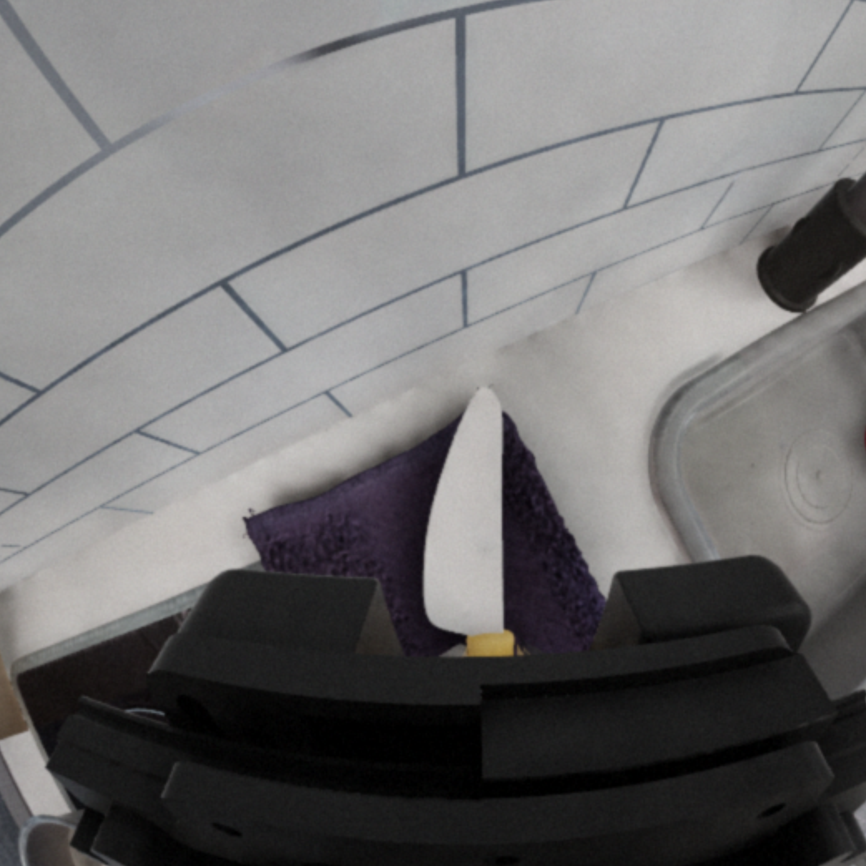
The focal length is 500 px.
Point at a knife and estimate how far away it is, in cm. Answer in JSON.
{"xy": [457, 584], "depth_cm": 14.3}
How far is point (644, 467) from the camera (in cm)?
18.8
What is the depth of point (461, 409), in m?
0.190
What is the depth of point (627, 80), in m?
0.081
